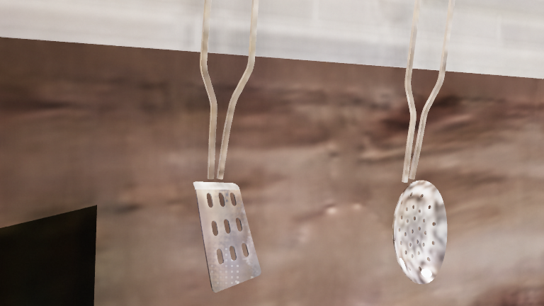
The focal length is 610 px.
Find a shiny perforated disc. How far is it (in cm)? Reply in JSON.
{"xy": [408, 200], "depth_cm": 28.5}
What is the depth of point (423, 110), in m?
0.285
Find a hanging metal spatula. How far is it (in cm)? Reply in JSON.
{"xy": [221, 281], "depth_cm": 22.8}
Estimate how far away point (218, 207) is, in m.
0.242
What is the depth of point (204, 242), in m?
0.229
